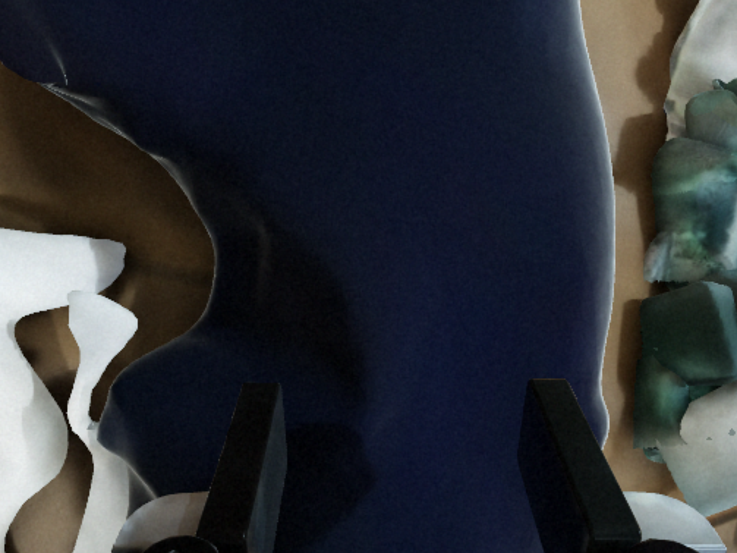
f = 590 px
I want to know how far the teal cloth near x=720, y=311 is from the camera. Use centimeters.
Somewhere near 24.8 centimetres.
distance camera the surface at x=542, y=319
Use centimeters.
About 17.2 centimetres.
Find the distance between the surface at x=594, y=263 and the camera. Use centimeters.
Approximately 18.2 centimetres.
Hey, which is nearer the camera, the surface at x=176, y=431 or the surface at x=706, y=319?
The closer one is the surface at x=176, y=431.
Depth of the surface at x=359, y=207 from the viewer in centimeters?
About 15.3 centimetres from the camera.
